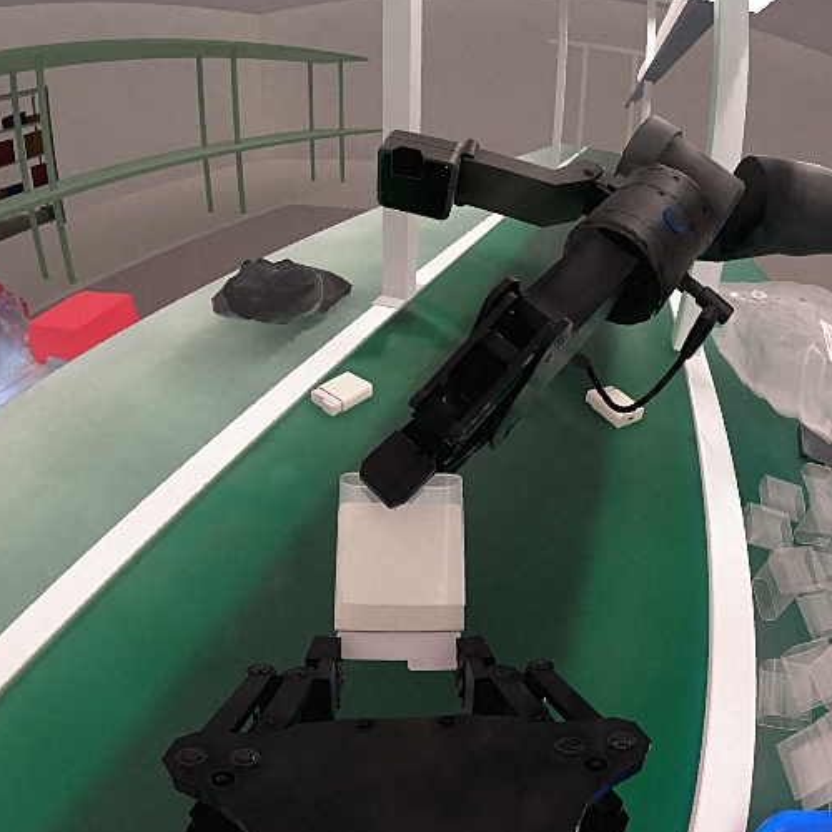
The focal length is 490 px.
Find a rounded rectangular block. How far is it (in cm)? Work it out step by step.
Pixel: (370, 534)
Edges: (337, 539), (463, 539)
Span in pixels = 463 - 337 = 126 px
Actual span ≈ 4.0 cm
Distance = focal length × actual span / span in pixels = 490 × 4.0 / 126 = 15.6 cm
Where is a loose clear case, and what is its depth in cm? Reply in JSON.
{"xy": [819, 669], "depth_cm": 18.0}
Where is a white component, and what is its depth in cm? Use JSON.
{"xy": [415, 643], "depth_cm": 13.3}
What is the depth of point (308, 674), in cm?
10.9
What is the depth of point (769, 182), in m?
0.213
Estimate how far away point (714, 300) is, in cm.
19.7
